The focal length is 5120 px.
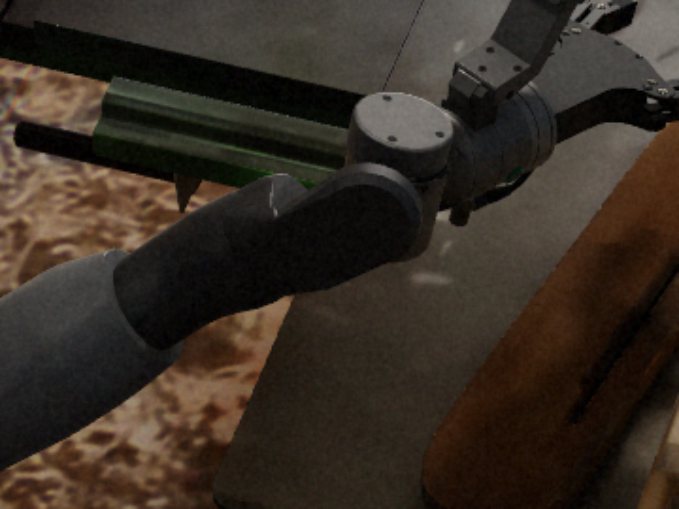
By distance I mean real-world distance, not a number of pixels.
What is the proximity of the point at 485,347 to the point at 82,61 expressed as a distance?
0.38m

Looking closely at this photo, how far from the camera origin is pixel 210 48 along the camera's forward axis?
3250 millimetres

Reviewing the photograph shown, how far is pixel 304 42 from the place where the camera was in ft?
10.68

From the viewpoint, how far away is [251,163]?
127.24 inches

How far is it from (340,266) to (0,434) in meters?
0.24

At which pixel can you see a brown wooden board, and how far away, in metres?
(600, 308), 3.068 metres

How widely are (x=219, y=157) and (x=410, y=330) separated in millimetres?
223

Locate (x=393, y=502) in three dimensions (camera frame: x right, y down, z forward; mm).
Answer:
(31, 145, 2983)

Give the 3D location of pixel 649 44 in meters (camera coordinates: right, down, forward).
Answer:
(0.198, -0.134, 3.255)

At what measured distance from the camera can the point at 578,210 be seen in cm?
315.1

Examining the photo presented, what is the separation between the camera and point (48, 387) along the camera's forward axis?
2.90 metres

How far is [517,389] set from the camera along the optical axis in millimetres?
3022

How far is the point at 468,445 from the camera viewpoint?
2990mm

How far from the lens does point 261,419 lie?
3.03 metres

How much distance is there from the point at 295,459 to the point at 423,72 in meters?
0.34
